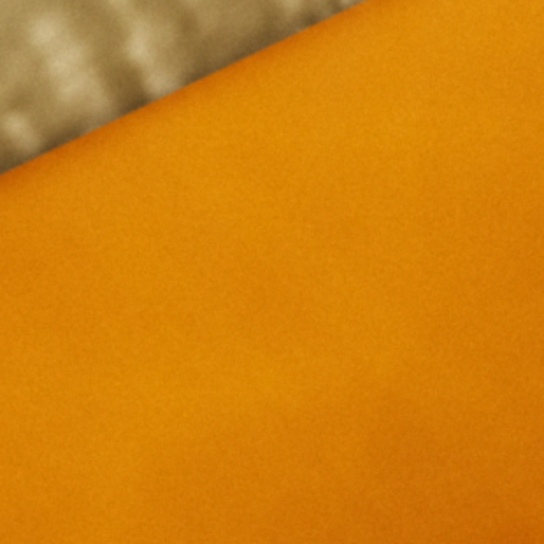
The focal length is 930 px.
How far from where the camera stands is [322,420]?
0.126 metres

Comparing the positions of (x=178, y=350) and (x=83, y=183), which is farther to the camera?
(x=83, y=183)

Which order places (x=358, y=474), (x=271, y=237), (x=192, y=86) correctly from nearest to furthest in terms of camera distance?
(x=358, y=474)
(x=271, y=237)
(x=192, y=86)

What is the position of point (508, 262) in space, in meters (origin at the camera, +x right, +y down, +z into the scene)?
(0.037, -0.001, 0.143)

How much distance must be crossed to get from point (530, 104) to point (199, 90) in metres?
0.060

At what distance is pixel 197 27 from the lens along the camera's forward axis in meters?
0.164

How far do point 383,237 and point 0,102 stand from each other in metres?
0.064

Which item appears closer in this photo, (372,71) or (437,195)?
(437,195)

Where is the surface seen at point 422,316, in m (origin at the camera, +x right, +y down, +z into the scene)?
(0.022, 0.007, 0.137)

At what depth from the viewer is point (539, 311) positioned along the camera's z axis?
0.450ft

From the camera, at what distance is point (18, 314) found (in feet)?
0.453

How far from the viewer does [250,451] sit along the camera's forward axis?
0.123 meters

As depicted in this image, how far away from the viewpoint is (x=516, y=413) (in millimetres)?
126

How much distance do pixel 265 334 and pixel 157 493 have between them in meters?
0.028

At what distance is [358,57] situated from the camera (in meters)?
0.176

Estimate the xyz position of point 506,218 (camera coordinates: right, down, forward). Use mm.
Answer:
(38, -9, 149)

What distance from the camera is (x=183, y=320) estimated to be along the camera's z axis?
13.7cm

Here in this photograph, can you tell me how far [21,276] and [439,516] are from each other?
71 mm

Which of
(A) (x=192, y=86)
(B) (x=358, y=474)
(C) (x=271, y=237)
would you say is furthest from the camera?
(A) (x=192, y=86)

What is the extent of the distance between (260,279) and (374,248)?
0.062ft

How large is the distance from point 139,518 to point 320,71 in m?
0.092

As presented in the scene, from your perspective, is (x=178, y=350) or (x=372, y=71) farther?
(x=372, y=71)

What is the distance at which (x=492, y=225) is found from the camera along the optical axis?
0.487 ft
